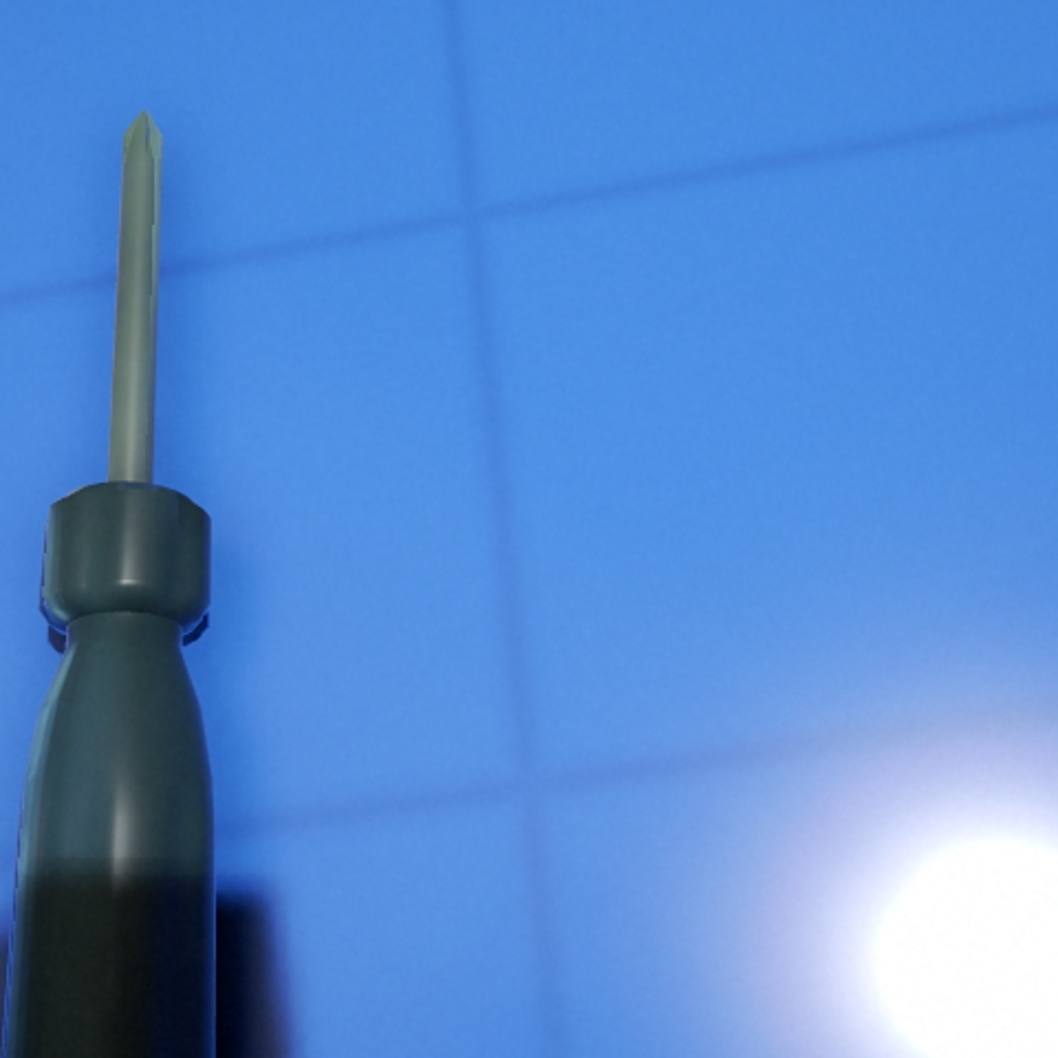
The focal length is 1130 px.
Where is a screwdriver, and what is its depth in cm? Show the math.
Pixel: (106, 721)
Edges: (40, 584), (211, 584)
Size in pixels = 211 − 40 = 171 px
Actual size ≈ 2.1 cm
Distance = focal length × actual size / size in pixels = 1130 × 2.1 / 171 = 13.9 cm
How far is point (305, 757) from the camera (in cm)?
14.9
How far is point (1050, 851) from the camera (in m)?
0.134
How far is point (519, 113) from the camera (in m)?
0.184
